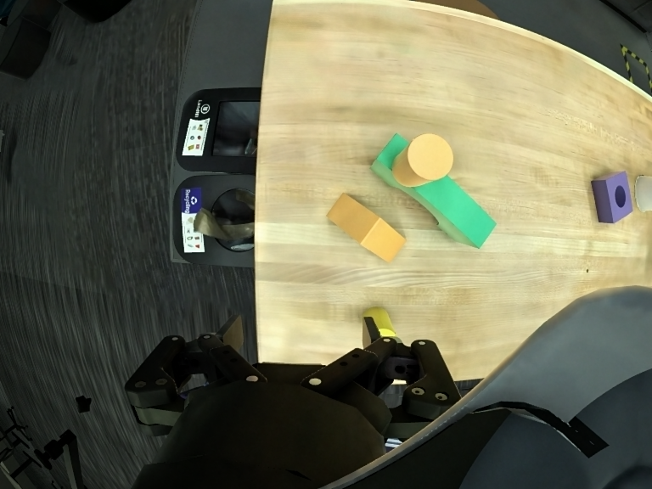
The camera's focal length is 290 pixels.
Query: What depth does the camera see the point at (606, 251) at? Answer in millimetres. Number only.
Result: 346
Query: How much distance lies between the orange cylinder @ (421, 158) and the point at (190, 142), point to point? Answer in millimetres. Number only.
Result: 837
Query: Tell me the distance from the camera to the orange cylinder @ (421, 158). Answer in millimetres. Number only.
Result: 206
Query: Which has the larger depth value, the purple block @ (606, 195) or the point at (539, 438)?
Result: purple block @ (606, 195)
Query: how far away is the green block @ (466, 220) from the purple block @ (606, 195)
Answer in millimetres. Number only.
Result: 312
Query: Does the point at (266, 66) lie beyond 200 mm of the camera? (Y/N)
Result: Y
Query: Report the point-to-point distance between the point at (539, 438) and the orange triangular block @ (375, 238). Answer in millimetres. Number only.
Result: 309
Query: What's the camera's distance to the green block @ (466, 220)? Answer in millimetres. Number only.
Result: 285
